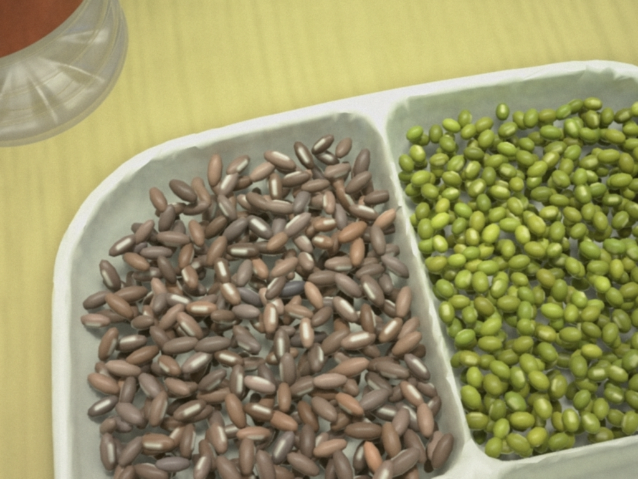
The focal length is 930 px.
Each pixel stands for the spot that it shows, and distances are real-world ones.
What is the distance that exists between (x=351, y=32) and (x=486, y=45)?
3.7 centimetres

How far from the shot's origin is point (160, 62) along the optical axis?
0.844ft

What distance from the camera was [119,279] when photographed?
21.2 cm

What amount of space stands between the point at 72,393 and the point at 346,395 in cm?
5.7

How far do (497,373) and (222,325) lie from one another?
60mm

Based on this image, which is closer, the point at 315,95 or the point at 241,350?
the point at 241,350

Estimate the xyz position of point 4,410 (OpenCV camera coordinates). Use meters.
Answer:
(-0.071, 0.039, 0.211)

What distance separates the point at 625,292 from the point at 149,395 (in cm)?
10.4

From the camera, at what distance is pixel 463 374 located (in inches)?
7.89

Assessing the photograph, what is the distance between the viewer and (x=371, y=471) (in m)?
0.19

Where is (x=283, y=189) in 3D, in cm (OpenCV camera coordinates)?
(-0.9, -1.2, 22.7)

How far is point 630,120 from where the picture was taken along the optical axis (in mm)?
224

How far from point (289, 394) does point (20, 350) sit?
0.07 meters

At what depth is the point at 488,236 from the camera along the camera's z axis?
0.21 metres

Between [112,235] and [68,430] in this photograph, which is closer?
[68,430]

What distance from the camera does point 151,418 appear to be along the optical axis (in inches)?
7.65

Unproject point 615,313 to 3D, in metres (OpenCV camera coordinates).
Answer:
(0.063, 0.016, 0.199)

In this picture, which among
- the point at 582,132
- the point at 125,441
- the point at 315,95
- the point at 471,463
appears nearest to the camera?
the point at 471,463

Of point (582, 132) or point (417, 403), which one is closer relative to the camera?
point (417, 403)

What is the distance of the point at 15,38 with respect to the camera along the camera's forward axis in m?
0.21

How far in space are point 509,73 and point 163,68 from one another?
0.10 m

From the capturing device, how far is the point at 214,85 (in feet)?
0.83

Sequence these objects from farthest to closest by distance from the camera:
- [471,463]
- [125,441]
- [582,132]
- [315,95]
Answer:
[315,95] > [582,132] > [125,441] > [471,463]
